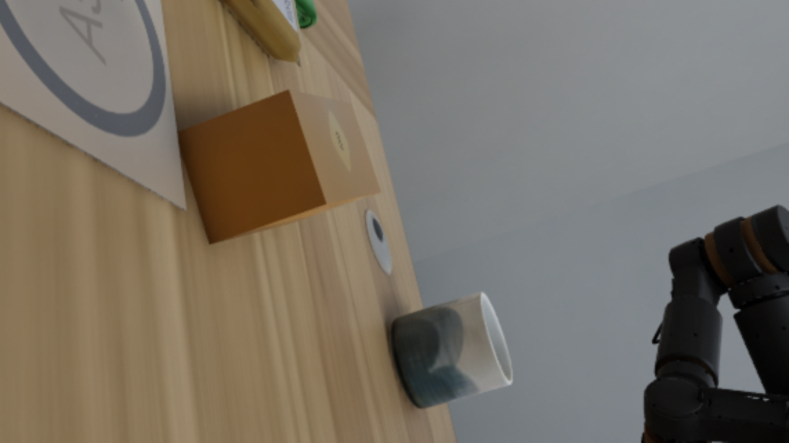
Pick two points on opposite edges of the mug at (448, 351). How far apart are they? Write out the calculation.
Physical size ≈ 8.9 cm
Opposite edges: (435, 305), (463, 398)
Size in pixels = √((463 − 435)² + (398 − 305)²) = 97 px
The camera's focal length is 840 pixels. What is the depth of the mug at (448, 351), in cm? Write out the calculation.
Depth = focal length × physical size / size in pixels = 840 × 8.9 / 97 = 77.1 cm
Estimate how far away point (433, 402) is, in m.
0.793
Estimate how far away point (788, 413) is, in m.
0.845
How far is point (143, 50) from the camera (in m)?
0.514
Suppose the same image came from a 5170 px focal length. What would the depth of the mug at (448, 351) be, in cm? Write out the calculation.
Depth = focal length × physical size / size in pixels = 5170 × 8.9 / 97 = 474.4 cm
